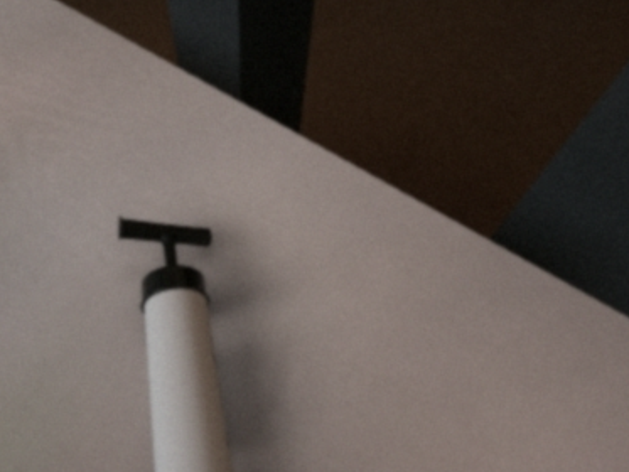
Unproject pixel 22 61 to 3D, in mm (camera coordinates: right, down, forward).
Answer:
(-301, -177, 386)

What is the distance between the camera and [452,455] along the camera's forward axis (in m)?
0.201

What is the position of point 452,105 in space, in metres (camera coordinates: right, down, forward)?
(0.469, -0.458, 1.786)

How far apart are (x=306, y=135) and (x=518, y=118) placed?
0.767m

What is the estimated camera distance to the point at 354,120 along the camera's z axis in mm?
1678

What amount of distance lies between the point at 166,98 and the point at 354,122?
4.457 feet

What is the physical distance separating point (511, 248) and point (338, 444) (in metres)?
0.317

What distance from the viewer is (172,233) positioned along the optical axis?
0.236 m

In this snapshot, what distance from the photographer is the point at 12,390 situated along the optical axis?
0.593 ft

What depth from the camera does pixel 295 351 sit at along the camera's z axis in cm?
22.4

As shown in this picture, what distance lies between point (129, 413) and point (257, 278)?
11.2 centimetres

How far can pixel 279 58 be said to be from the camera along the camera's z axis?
60.9cm

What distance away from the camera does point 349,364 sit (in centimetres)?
22.4

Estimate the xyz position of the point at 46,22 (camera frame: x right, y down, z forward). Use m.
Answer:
(-0.305, -0.237, 0.437)

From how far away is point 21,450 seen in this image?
0.162 meters

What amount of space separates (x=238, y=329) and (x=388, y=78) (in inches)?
70.89

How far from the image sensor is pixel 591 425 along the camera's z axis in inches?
8.78
